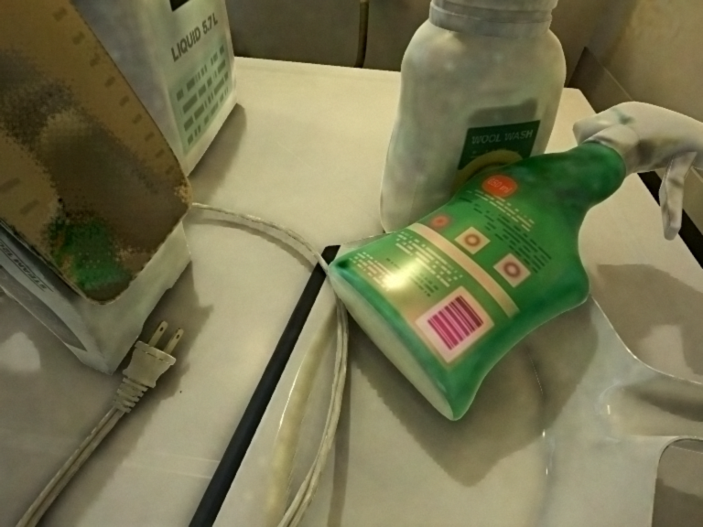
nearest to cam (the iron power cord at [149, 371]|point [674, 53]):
The iron power cord at [149, 371].
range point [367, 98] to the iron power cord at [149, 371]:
47 cm.
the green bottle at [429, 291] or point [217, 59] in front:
The green bottle at [429, 291].
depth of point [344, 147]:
47 cm.
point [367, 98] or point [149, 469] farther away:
Point [367, 98].
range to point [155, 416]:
24 cm.
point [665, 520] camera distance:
21 cm.
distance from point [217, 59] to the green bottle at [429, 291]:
38 cm.
